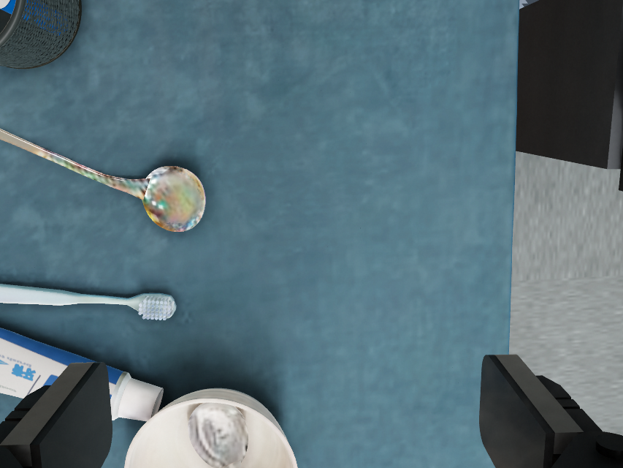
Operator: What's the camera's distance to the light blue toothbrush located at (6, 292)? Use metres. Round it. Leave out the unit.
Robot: 0.45
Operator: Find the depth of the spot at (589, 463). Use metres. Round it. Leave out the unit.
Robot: 0.10
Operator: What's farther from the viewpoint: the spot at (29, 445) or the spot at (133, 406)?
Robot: spot at (133, 406)
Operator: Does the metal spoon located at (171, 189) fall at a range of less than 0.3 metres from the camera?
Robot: no
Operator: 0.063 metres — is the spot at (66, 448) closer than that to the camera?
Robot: no
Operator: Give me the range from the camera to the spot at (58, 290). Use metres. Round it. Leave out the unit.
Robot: 0.45
